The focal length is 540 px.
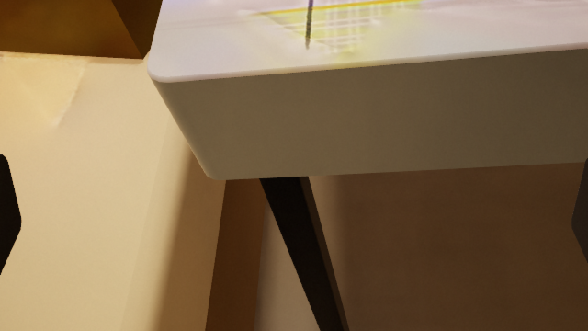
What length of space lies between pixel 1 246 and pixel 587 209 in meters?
0.099

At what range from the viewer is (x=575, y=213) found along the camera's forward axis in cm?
9.6

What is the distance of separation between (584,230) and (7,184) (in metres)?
0.099

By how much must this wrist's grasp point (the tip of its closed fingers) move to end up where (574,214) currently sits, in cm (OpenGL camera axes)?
(5.0, -0.4, -0.1)

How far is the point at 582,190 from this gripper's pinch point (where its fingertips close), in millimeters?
50

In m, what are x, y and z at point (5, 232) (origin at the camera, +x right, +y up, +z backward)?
(-0.049, -0.011, -0.092)

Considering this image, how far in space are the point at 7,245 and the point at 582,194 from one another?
0.099 metres

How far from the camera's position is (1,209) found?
3.56 inches

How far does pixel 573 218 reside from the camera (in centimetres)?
9.6

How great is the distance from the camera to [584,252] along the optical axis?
93mm

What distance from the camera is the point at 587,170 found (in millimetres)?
92

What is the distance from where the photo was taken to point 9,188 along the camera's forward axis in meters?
0.093

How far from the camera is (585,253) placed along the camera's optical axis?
3.64 inches

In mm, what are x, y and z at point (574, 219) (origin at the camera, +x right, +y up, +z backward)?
(50, -10, -96)

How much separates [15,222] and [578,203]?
0.326ft

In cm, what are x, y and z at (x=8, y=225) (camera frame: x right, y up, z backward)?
(-4.9, -1.0, -9.3)

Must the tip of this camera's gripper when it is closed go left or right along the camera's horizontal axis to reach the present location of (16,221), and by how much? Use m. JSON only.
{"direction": "left", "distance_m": 0.050}

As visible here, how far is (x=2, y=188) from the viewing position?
0.091 meters

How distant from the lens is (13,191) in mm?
94
